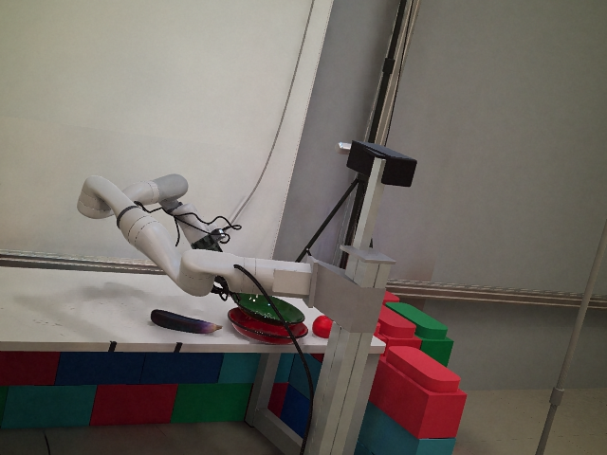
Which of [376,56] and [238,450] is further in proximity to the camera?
[376,56]

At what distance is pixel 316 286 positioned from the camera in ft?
9.292

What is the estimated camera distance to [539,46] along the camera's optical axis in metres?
4.588

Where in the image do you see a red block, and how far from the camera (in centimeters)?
(427, 387), 347.7 centimeters

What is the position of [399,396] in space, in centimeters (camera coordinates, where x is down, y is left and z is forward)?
(54.0, -30.7, 356.0)

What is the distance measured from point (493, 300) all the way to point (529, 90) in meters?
0.902

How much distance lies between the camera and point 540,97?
184.20 inches

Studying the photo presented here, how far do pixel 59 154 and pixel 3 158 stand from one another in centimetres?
18.2

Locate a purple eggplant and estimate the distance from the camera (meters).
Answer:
(202, 328), 3.199 meters

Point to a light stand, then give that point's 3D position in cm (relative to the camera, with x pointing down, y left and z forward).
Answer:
[349, 236], at (3.1, -15.7, 381.5)

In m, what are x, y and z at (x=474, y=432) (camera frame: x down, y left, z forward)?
(0.828, -0.690, 4.501)

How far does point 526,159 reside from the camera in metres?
4.750

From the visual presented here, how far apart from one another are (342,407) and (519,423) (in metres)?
2.091

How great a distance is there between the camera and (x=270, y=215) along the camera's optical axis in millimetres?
4106

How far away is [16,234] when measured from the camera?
3604 millimetres

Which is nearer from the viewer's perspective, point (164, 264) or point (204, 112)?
point (164, 264)

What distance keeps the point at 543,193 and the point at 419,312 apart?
40.27 inches

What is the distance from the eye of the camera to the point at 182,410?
3902 mm

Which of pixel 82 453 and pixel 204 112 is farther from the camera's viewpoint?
pixel 204 112

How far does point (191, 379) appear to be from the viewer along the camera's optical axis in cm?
388.1
